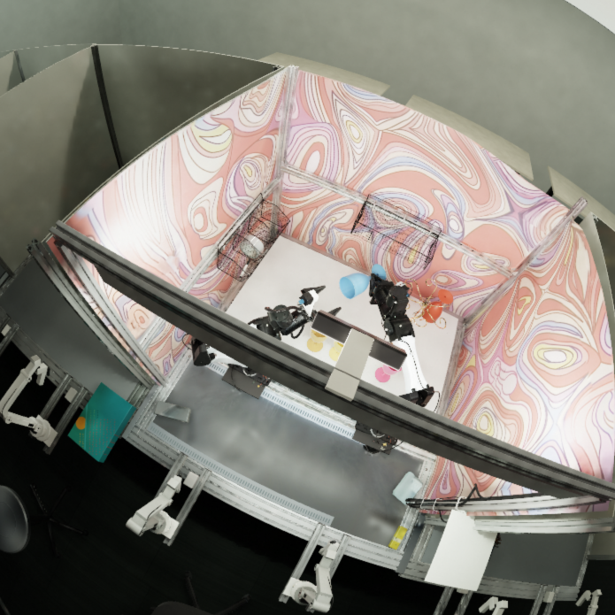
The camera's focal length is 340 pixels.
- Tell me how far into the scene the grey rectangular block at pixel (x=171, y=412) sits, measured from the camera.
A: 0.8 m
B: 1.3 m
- B
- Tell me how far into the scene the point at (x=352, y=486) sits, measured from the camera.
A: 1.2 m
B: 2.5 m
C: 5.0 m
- A
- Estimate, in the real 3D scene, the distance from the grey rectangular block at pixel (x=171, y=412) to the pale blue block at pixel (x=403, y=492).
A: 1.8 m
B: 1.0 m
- B
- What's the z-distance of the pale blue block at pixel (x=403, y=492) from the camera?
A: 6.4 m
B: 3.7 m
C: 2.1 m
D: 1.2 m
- D
